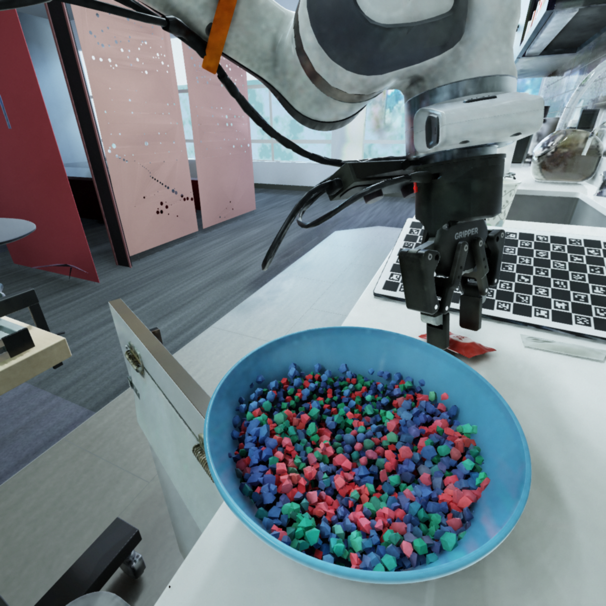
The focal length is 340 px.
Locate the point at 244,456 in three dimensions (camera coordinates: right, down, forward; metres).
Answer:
(-0.034, 0.089, 0.198)

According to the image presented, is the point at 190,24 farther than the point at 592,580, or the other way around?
the point at 190,24

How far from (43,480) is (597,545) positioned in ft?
5.005

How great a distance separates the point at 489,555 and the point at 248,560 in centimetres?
13.2

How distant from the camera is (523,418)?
0.899 ft

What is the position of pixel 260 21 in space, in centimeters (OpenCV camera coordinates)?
(-3.9, -25.8, 31.0)

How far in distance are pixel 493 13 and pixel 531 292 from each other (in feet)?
1.018

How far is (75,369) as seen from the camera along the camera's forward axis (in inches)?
67.73

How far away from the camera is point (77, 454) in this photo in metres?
1.267

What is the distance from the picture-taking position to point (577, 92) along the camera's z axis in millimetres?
911

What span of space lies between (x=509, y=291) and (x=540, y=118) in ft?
0.874

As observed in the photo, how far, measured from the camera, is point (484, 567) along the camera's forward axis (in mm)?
181

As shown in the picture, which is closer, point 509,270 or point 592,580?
point 592,580

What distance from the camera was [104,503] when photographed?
109.8 cm

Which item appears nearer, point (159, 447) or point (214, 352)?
point (159, 447)

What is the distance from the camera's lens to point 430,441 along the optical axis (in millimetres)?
207

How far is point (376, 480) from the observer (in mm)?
202
